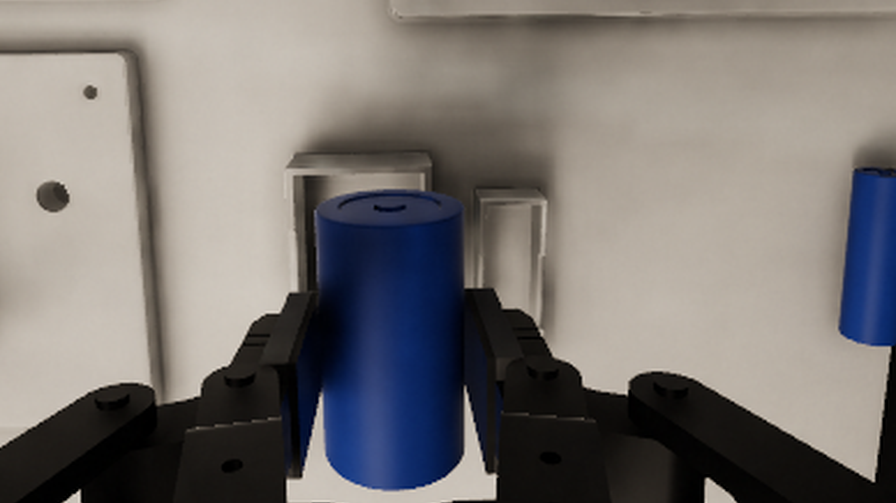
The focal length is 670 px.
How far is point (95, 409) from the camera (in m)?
0.10
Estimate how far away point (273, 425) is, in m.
0.09
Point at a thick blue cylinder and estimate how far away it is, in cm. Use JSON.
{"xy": [382, 372], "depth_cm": 13.6}
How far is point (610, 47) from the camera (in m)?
0.19
